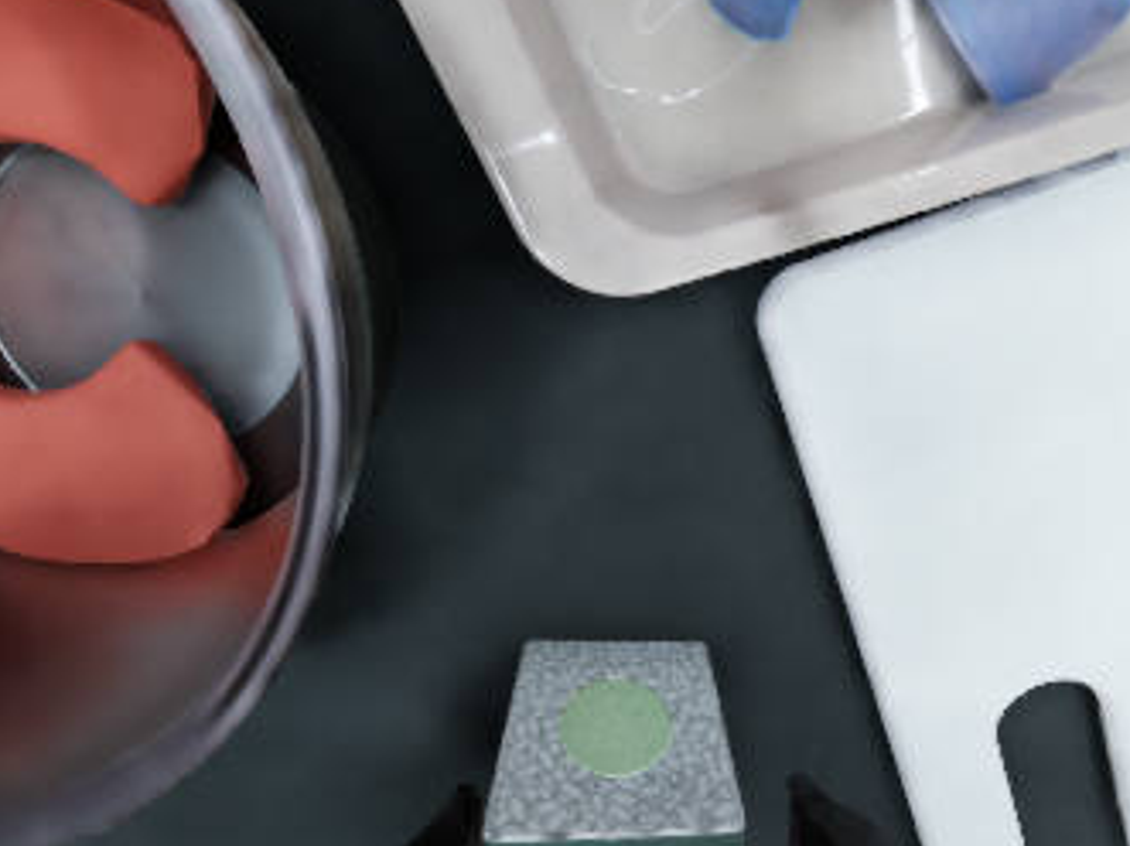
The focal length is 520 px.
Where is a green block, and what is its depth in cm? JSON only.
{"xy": [585, 776], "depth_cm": 7.8}
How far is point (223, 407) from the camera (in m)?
0.096
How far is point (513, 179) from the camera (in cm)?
7.5
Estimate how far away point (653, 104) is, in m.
0.084
